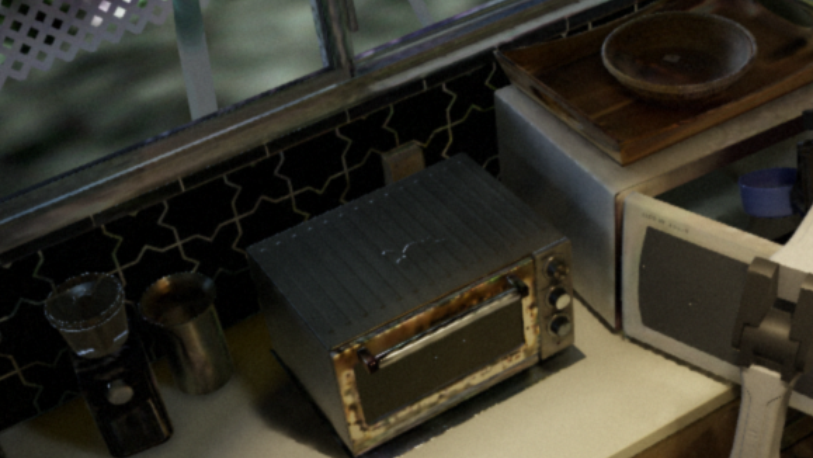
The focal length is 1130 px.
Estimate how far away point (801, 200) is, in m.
1.63
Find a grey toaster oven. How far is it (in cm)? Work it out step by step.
Pixel: (447, 270)
Edge pixels: (286, 372), (555, 228)
Apparent size = √((555 - 286)² + (372 - 228)²) = 305 px
Physical size ≈ 50.3 cm
Distance from the camera = focal length × physical size / apparent size = 1130 × 50.3 / 305 = 186.4 cm
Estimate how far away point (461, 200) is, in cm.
183.2
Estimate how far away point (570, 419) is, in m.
1.79
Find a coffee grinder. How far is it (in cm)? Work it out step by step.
Pixel: (96, 305)
Edge pixels: (75, 276), (141, 450)
Apparent size = √((141 - 75)² + (450 - 276)²) = 186 px
Physical size ≈ 30.1 cm
Distance from the camera = focal length × physical size / apparent size = 1130 × 30.1 / 186 = 182.9 cm
